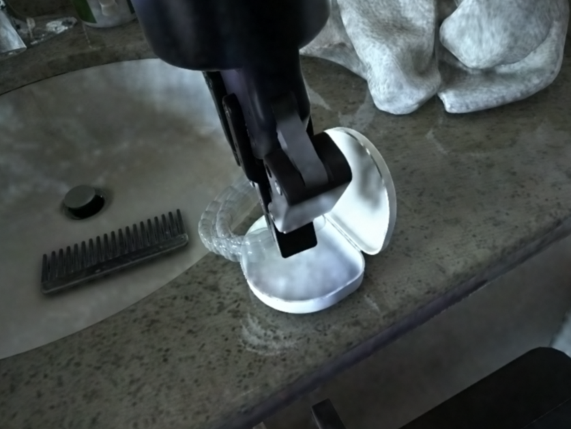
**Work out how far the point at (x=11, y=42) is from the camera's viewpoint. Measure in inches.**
About 18.4 inches from the camera.

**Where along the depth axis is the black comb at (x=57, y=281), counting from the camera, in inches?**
Around 20.8 inches.

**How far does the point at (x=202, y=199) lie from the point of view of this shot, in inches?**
23.1 inches.

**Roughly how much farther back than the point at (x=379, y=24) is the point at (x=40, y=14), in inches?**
Close to 8.4 inches.

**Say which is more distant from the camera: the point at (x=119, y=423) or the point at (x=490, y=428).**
That would be the point at (x=490, y=428).

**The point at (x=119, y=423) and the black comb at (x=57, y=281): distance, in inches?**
They're about 11.0 inches apart.

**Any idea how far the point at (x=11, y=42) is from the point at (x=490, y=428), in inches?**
19.8 inches

